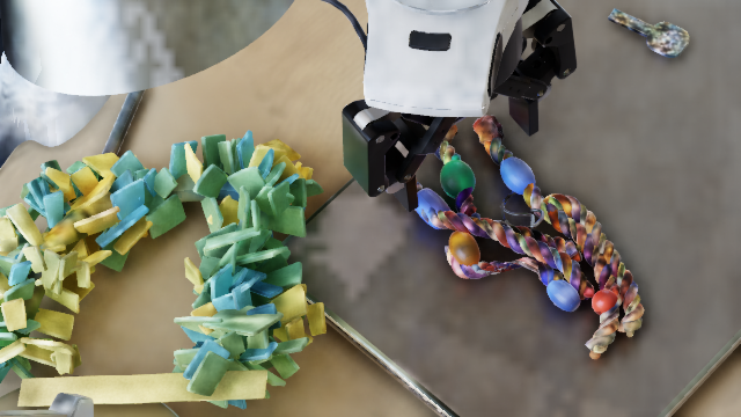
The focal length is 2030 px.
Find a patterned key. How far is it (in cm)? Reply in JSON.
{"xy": [662, 35], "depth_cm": 129.3}
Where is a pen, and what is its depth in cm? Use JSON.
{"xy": [116, 132], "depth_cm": 129.8}
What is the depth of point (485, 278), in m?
1.214
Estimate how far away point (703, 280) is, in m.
1.203
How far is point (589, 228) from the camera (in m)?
1.216
